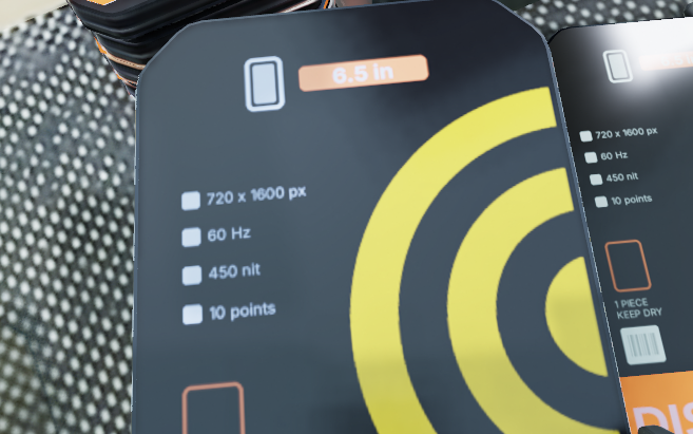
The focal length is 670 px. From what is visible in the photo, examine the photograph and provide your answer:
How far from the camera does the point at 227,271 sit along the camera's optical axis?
0.125 m

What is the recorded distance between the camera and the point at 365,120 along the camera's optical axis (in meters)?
0.134

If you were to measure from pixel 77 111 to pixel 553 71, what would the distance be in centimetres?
20.8

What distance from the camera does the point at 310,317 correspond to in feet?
0.400

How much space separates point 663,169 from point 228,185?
0.142 metres

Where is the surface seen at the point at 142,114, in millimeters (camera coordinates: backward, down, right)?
(-137, -21, -41)

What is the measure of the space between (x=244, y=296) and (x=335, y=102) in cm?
4.3

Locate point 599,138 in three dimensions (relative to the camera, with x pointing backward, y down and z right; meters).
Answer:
(-0.210, -0.024, 0.079)

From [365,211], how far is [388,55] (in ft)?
0.113

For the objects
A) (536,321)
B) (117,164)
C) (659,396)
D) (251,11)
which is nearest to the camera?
(536,321)

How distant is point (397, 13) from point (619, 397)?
0.283ft

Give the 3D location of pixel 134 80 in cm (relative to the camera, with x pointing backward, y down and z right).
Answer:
(-24.4, -4.9, -7.7)

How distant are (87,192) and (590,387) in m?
0.212

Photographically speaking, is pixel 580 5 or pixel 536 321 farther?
pixel 580 5

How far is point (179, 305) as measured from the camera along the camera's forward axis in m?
0.123

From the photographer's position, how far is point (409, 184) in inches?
5.10

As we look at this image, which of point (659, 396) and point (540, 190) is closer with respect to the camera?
point (540, 190)

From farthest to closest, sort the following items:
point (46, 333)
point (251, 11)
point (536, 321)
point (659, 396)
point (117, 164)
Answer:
point (117, 164), point (46, 333), point (251, 11), point (659, 396), point (536, 321)

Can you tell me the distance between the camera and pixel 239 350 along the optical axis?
120mm

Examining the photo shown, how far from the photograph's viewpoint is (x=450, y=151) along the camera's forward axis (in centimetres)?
13.1

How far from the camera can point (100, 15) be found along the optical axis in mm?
208

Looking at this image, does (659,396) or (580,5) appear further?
(580,5)

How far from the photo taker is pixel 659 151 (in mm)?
208
